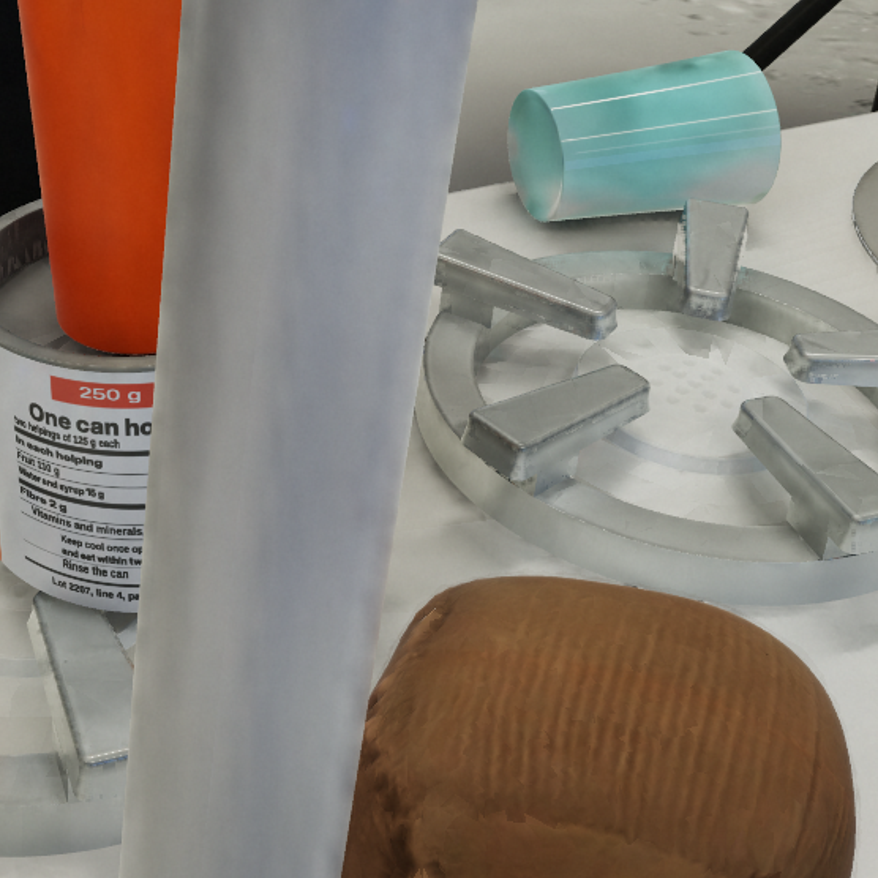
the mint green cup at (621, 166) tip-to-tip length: 3.1 in
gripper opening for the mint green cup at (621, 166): 1.7 in
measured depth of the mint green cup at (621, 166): 20.0 in
